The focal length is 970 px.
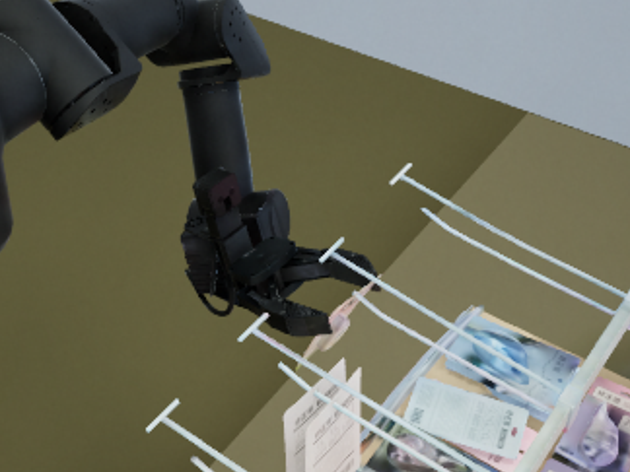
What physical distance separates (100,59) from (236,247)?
0.30 metres

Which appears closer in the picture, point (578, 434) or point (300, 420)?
point (300, 420)

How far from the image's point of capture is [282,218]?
4.182ft

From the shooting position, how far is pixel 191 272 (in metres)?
1.21

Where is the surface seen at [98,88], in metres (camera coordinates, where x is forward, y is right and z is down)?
(0.916, -0.209, -0.142)

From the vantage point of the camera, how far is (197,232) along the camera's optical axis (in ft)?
3.84

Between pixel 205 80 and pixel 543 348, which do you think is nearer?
pixel 205 80

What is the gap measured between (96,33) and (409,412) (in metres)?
0.65

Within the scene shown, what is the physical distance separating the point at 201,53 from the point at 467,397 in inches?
22.70

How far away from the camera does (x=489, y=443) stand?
126.2 centimetres

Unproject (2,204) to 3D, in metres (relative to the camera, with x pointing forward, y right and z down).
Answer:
(0.897, -0.295, -0.029)

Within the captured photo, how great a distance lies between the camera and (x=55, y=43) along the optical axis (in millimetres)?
909

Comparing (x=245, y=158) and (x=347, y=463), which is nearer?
(x=347, y=463)

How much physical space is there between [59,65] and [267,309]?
13.61 inches

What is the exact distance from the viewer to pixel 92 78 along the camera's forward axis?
0.92m

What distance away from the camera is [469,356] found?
136.7cm

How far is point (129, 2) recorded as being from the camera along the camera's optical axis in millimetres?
1035

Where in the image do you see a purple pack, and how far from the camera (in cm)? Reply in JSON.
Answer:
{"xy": [597, 449], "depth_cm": 123.9}

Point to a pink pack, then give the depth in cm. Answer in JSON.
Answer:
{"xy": [341, 321], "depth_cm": 106.2}
